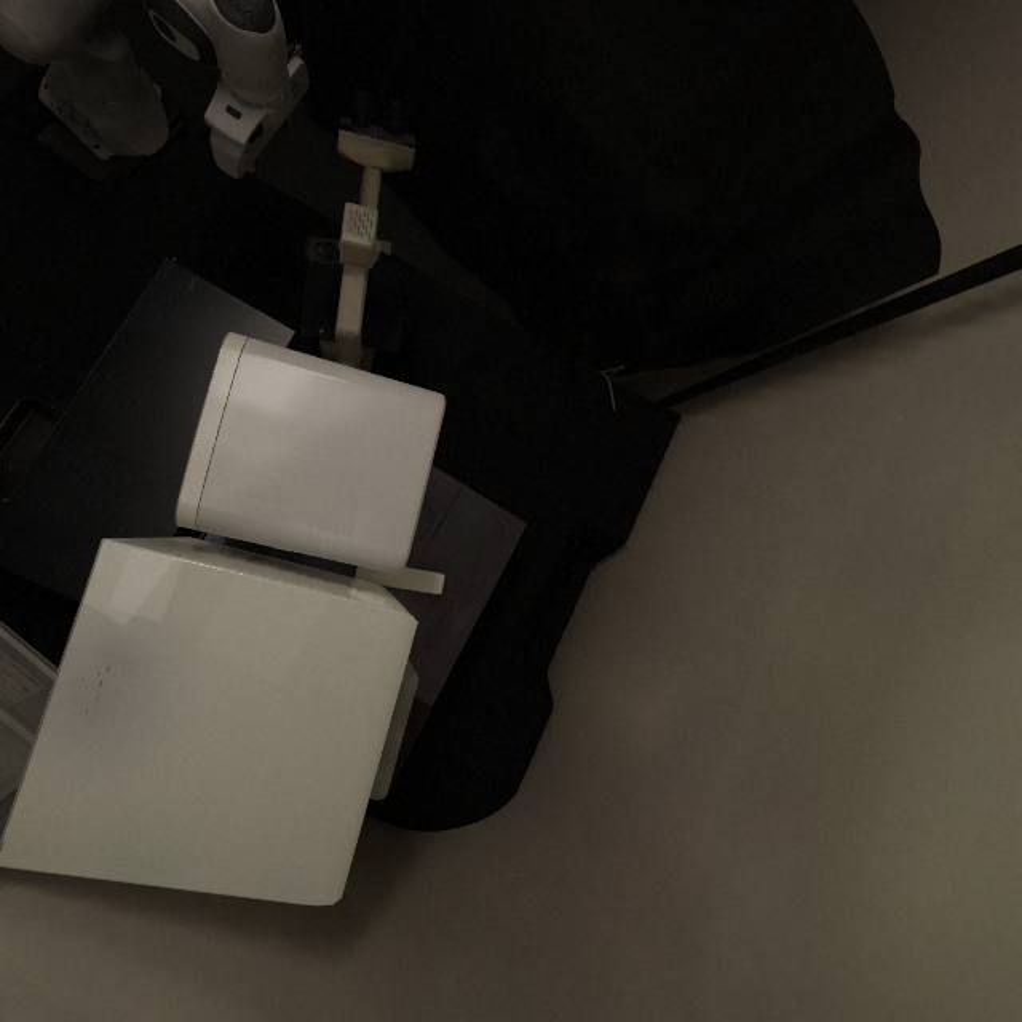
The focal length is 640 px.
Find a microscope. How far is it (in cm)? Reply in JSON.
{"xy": [356, 320], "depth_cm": 99.3}
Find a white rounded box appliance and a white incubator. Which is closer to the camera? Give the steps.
White rounded box appliance: pixel (334, 435), depth: about 83.3 cm
White incubator: pixel (227, 705), depth: about 69.5 cm
Comparison: 69.5 < 83.3
Closer to the camera: white incubator
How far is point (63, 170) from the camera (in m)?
1.27
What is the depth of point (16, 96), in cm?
125.5
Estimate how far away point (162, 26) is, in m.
0.81
